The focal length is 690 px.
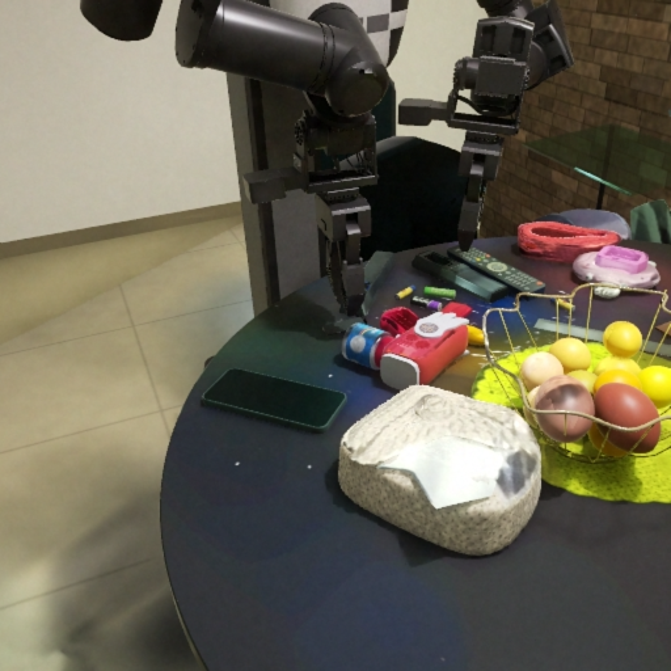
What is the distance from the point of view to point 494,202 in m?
2.759

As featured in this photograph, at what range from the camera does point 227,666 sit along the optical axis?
0.577 meters

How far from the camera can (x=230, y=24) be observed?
0.698 meters

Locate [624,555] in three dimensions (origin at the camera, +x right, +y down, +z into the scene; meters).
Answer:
(0.275, 0.209, 0.659)

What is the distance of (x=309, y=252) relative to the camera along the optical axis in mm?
1457

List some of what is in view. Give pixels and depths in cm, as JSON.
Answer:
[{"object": "phone", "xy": [275, 392], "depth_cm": 89.1}, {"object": "blue cylindrical container", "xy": [363, 346], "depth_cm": 91.9}, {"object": "off-white rounded block", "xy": [456, 461], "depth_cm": 68.8}]

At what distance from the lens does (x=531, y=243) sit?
1198 mm

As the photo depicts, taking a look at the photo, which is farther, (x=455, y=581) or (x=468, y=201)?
(x=468, y=201)

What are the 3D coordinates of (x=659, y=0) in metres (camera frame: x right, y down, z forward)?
(0.840, -0.867, 1.795)

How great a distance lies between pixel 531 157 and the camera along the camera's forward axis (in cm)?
246.5

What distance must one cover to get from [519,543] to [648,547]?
4.77 inches

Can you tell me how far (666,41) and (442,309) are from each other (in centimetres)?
124.7

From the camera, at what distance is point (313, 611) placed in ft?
2.033

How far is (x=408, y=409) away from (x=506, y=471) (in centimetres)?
13.6

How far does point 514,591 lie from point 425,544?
0.309 ft

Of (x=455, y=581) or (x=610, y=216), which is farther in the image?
(x=610, y=216)

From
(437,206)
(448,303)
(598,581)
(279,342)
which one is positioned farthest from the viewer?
(437,206)

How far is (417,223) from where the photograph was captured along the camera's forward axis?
1.913 meters
